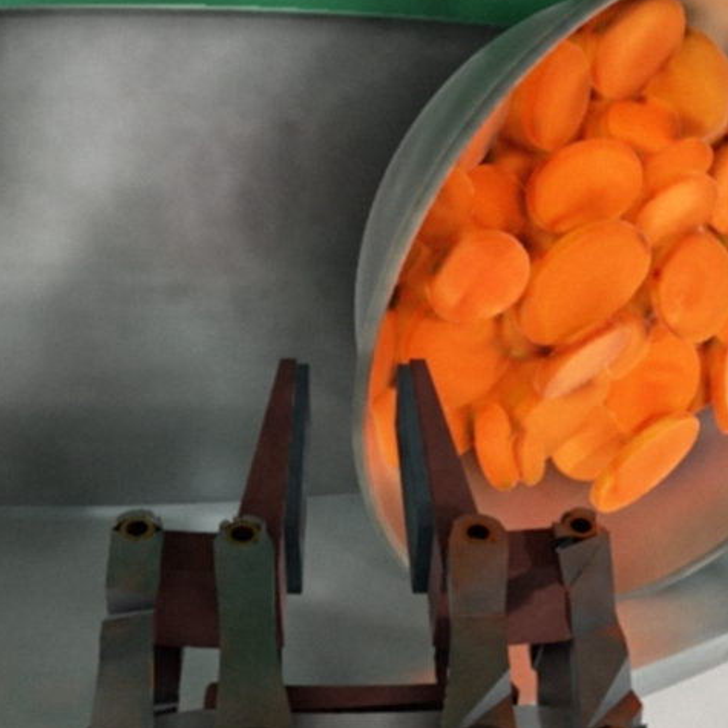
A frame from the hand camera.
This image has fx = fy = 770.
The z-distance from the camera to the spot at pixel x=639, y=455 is 26.6 cm.
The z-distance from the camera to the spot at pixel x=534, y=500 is 30.0 cm.
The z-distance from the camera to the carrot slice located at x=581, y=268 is 21.4 cm.
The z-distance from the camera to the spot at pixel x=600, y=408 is 26.9 cm.
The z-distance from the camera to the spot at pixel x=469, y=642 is 10.9 cm.
